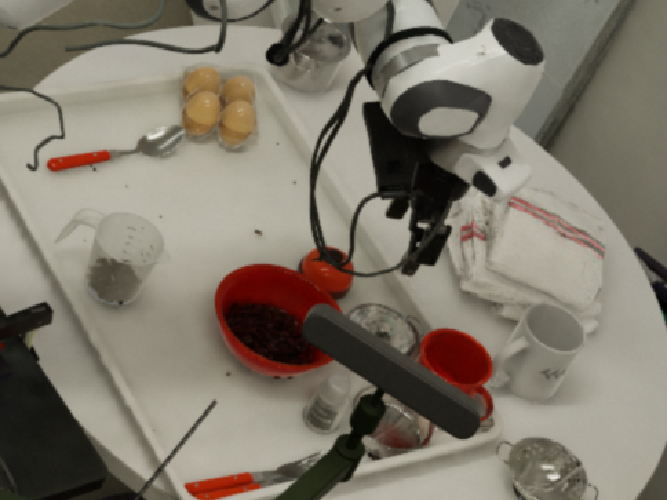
- distance from camera to the white mug @ (529, 353): 9.3 feet
- point (76, 300) camera depth: 8.8 feet
- the spoon @ (149, 142) range from camera: 9.7 feet
- the eggs @ (204, 110) depth estimate: 9.6 feet
- dist the eggs @ (204, 110) to the spoon @ (149, 142): 0.3 feet
- measured distance the white mug @ (529, 353) to the steel colander @ (561, 492): 0.6 feet
